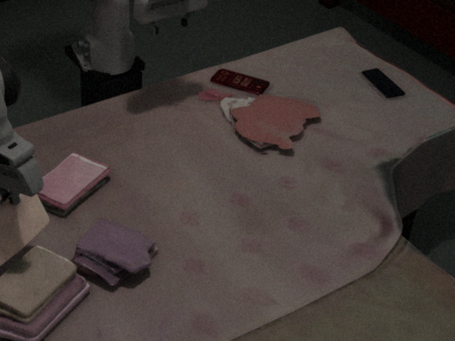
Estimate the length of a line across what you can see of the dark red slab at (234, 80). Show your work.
Physical size ≈ 16.6 cm
Opposite edges: (214, 74), (266, 89)
Size in pixels = sqrt((266 - 214)^2 + (89 - 74)^2) = 54 px
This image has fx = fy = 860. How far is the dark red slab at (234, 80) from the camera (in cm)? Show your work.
Depth = focal length * physical size / size in pixels = 860 * 16.6 / 54 = 264.4 cm
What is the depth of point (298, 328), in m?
1.86
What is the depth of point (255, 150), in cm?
233.2
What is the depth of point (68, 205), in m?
2.09
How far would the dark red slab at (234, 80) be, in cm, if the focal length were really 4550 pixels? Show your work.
Depth = focal length * physical size / size in pixels = 4550 * 16.6 / 54 = 1398.7 cm
